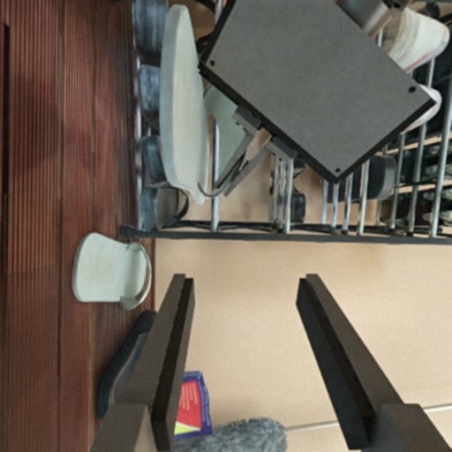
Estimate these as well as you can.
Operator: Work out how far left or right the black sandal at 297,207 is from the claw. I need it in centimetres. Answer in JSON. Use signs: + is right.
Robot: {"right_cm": 12.5}
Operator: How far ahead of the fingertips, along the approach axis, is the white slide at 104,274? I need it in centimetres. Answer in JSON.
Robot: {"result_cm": 26.6}
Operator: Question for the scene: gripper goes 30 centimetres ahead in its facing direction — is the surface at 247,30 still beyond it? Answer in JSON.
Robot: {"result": false}
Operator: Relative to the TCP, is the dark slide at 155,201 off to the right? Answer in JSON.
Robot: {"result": false}
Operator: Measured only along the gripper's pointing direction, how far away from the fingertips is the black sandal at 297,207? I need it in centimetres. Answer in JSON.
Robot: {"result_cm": 36.1}
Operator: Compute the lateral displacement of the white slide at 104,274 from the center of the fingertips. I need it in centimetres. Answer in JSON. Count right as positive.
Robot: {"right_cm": -20.7}
